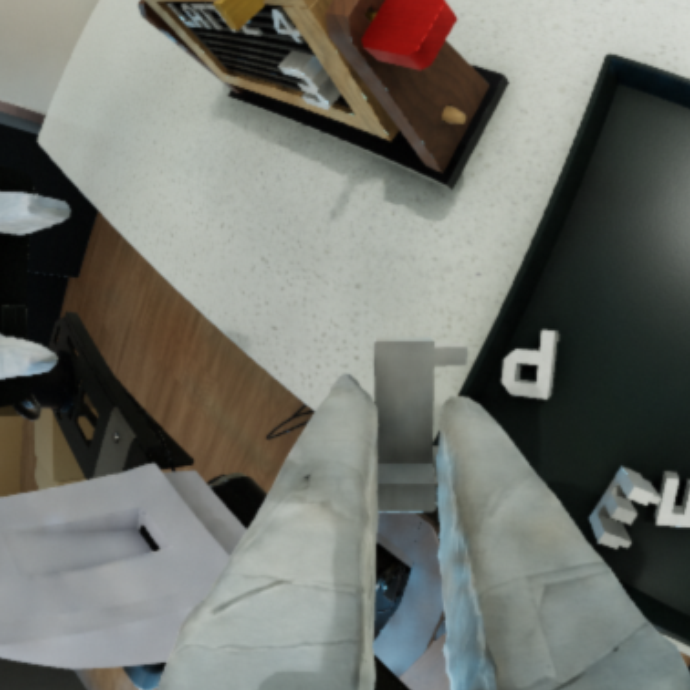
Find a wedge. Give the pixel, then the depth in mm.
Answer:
[236,17], 121 mm

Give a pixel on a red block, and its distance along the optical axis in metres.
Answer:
(429, 20), 0.115 metres

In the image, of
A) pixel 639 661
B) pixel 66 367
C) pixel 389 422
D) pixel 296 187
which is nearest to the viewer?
pixel 639 661

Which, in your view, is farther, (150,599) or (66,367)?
(66,367)

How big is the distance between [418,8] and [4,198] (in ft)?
0.515

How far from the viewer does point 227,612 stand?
0.118ft

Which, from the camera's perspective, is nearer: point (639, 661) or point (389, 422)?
point (639, 661)

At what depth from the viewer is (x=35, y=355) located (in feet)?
0.413

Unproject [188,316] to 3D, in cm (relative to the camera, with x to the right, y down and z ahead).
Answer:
(-59.5, -9.8, 165.6)

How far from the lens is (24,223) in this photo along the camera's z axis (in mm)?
135

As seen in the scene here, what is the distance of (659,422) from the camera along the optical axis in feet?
0.547

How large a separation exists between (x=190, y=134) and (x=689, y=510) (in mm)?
444

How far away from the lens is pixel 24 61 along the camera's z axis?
1.107 metres

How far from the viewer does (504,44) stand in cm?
20.5

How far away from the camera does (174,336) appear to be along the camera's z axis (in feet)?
5.618

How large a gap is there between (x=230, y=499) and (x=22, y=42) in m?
1.674

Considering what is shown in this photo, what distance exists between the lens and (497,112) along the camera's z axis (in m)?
0.210

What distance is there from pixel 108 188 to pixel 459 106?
1.391 ft

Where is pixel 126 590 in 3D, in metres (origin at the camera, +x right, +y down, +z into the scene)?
(-0.167, 0.189, 0.285)
